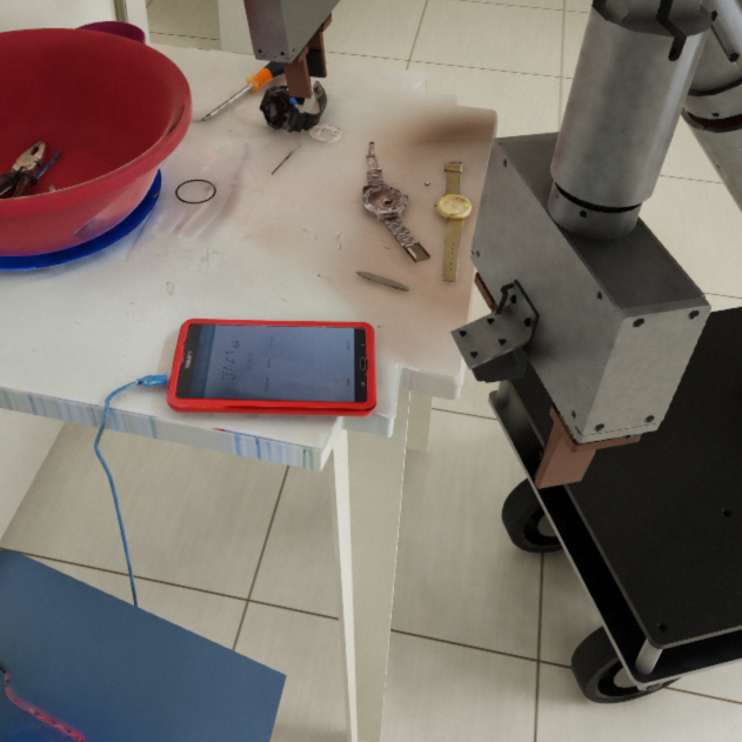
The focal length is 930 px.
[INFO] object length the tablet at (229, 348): 7.3 inches.
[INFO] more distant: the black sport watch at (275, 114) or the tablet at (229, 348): The black sport watch.
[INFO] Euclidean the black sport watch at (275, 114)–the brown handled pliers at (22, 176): 12.4 inches.
